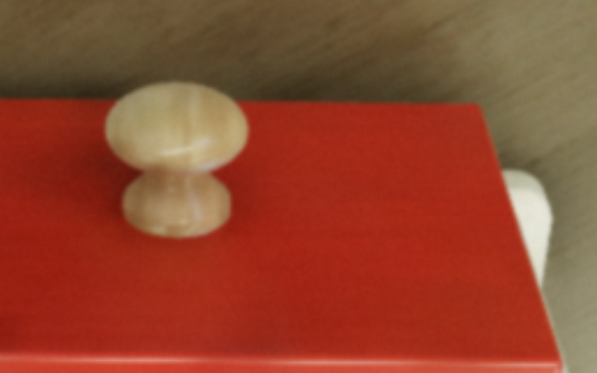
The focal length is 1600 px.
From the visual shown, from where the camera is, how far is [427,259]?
0.256 metres

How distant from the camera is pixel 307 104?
12.00 inches

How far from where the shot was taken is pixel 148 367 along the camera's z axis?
9.05 inches

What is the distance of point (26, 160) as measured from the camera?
281 mm

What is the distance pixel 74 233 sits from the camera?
0.850ft

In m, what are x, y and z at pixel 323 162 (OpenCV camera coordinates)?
(0.004, -0.004, 0.284)

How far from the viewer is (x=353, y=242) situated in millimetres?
260

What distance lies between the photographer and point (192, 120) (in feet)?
0.824

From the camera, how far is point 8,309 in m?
0.239

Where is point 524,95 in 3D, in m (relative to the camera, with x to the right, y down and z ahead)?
(0.044, -0.018, 0.320)

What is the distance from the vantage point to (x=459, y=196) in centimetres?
27.5
